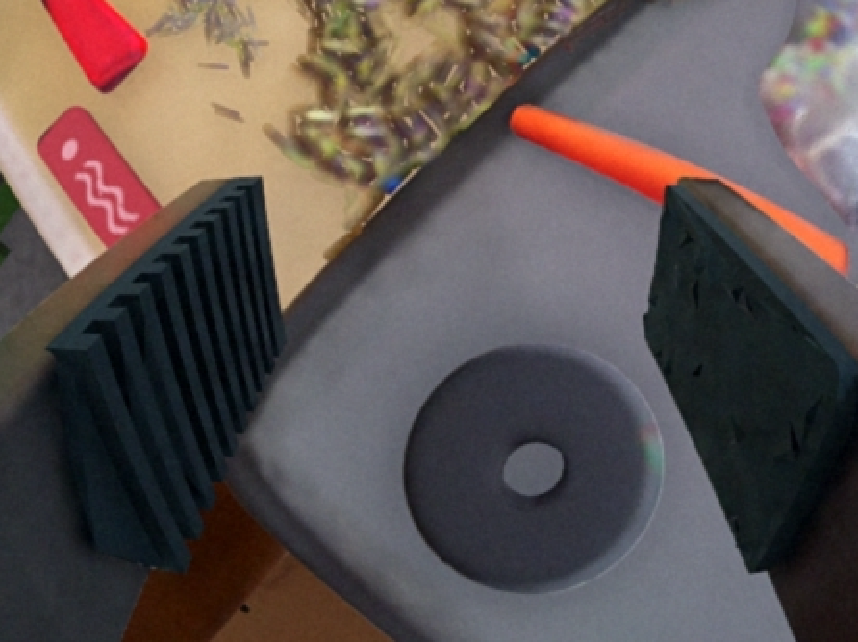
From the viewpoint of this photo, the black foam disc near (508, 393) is 0.135 m away.
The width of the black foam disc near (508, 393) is 0.062 m.
